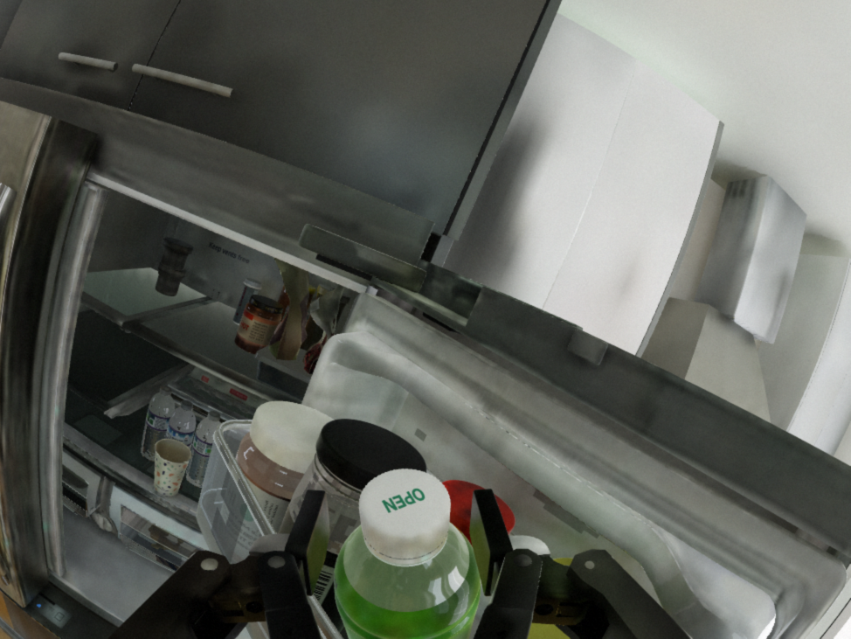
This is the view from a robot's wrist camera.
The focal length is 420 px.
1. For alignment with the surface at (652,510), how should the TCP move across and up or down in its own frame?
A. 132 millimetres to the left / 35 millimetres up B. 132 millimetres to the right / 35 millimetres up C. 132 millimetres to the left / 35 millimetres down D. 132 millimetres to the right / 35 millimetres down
D
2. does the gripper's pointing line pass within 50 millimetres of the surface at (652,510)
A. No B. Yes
A
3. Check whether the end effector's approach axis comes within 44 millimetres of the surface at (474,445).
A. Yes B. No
B
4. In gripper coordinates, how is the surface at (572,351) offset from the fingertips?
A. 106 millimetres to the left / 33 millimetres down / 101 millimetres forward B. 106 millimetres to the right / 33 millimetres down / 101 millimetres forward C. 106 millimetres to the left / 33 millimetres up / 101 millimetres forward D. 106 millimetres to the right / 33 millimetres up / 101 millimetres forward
D
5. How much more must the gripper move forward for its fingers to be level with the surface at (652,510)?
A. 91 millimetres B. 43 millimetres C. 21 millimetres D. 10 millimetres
C
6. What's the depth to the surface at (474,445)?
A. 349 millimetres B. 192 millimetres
A
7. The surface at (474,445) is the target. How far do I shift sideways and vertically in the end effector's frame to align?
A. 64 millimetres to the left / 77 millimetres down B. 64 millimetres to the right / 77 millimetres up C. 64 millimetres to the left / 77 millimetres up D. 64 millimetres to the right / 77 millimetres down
D
